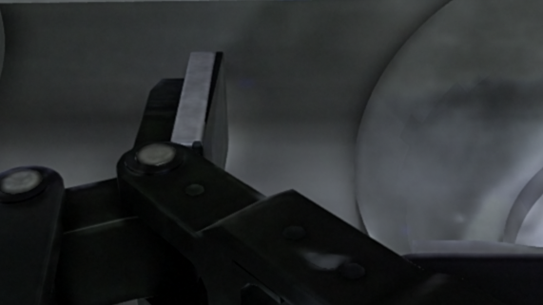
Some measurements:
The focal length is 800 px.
Give the vertical distance between the gripper's pointing direction and the spot at pixel (267, 74) in the hand-mounted camera view. No need to be exact.
5 centimetres down

Forward gap along the approach axis between gripper tips and the spot at pixel (267, 74)? No need to be exact.
9 centimetres

teleop check: sideways distance from claw to the spot at pixel (267, 74)? No need to be exact.
4 centimetres to the left

